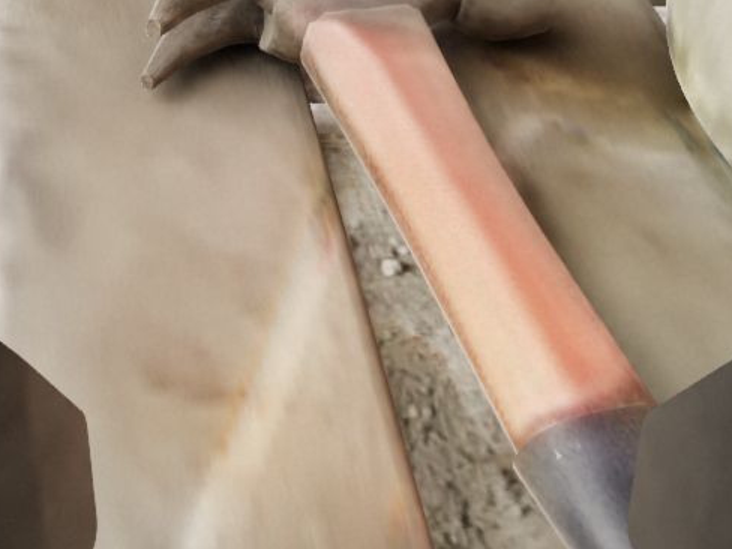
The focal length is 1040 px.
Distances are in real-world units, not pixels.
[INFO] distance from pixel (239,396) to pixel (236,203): 4.4 cm
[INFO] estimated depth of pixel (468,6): 23.6 cm
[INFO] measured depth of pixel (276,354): 17.4 cm
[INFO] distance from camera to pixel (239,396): 16.7 cm
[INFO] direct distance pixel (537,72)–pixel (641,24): 4.1 cm
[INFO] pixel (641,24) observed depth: 27.0 cm
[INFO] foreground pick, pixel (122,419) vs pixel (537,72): pixel (122,419)
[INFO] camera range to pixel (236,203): 19.5 cm
